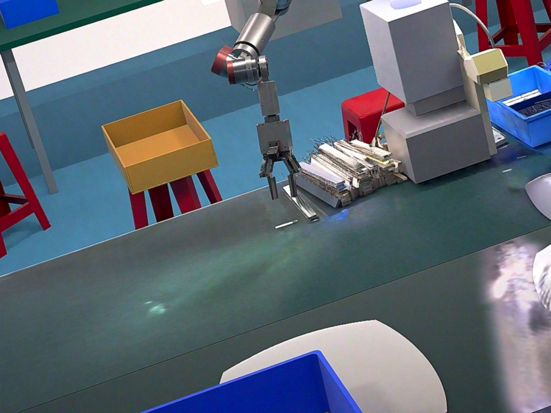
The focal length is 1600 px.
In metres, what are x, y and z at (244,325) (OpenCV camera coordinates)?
(-0.074, 0.285, 3.841)

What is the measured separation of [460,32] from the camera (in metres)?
4.406

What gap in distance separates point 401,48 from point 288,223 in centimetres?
56.1

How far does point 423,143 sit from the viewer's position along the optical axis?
4298mm

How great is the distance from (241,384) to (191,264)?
102.2 centimetres

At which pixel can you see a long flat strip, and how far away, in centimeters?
(353, 151), 451.7 centimeters

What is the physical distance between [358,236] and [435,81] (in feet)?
1.706

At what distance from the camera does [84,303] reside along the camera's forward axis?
4184 millimetres

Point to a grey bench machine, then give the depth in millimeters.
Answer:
(418, 45), 4307 millimeters

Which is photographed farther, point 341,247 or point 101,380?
point 341,247

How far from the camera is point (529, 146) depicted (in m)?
4.396

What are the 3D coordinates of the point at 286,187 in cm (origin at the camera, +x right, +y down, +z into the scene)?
(3.1, -5.4, 452.3)

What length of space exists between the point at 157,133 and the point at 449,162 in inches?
77.07

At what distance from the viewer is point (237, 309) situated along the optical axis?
392.9 centimetres

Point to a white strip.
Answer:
(384, 152)

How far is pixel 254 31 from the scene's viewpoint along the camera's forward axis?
4.606 metres

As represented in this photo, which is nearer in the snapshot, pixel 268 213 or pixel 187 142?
pixel 268 213

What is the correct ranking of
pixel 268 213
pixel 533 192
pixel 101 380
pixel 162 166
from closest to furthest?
pixel 101 380, pixel 533 192, pixel 268 213, pixel 162 166

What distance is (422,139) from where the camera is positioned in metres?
4.292

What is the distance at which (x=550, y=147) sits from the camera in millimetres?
4352
